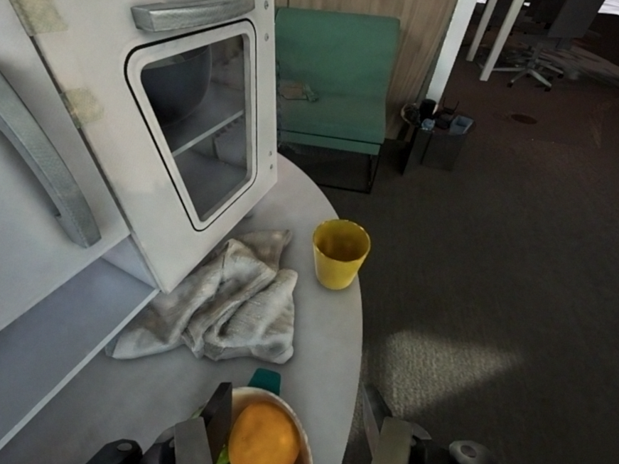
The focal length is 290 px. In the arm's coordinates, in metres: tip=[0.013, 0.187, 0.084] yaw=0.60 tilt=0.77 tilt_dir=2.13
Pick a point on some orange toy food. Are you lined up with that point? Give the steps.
Orange toy food: at (258, 449)
Spot straight below the gripper: (291, 443)
Offset right in the image: about -0.027 m
Offset up in the image: about -0.006 m
Image right, in the arm's axes = (cos(yaw), sin(yaw)) = (cos(0.60), sin(0.60)) = (0.825, 0.565)
Image up, in the arm's axes = (-sin(yaw), cos(yaw)) = (-0.565, 0.825)
Move = offset right * image right + offset up * image up = -0.027 * (0.825, 0.565) + (-0.006) * (-0.565, 0.825) = (-0.019, -0.020) m
Target = tip + move = (0.013, 0.187) + (-0.019, -0.020) = (-0.006, 0.167) m
Distance to move = sqrt((-0.019)^2 + (-0.020)^2) = 0.028 m
Lined up (within 0.02 m)? 0.028 >= 0.02, so no
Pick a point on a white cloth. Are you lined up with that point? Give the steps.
White cloth: at (254, 285)
Spot straight below the gripper: (291, 443)
Offset right in the image: about -0.051 m
Offset up in the image: about 0.159 m
Image right, in the arm's axes = (cos(yaw), sin(yaw)) = (cos(0.60), sin(0.60)) = (0.825, 0.565)
Image up, in the arm's axes = (-sin(yaw), cos(yaw)) = (-0.565, 0.825)
Move = offset right * image right + offset up * image up = -0.051 * (0.825, 0.565) + 0.159 * (-0.565, 0.825) = (-0.132, 0.102) m
Target = tip + move = (0.013, 0.187) + (-0.132, 0.102) = (-0.119, 0.289) m
Distance to move = sqrt((-0.132)^2 + 0.102^2) = 0.167 m
Lined up (within 0.02 m)? 0.167 >= 0.02, so no
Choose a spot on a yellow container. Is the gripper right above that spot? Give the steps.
Yellow container: at (340, 238)
Spot straight below the gripper: (291, 443)
Offset right in the image: about 0.066 m
Offset up in the image: about 0.243 m
Image right, in the arm's axes = (cos(yaw), sin(yaw)) = (cos(0.60), sin(0.60)) = (0.825, 0.565)
Image up, in the arm's axes = (-sin(yaw), cos(yaw)) = (-0.565, 0.825)
Move = offset right * image right + offset up * image up = 0.066 * (0.825, 0.565) + 0.243 * (-0.565, 0.825) = (-0.083, 0.238) m
Target = tip + move = (0.013, 0.187) + (-0.083, 0.238) = (-0.070, 0.425) m
Distance to move = sqrt((-0.083)^2 + 0.238^2) = 0.252 m
Lined up (within 0.02 m)? 0.252 >= 0.02, so no
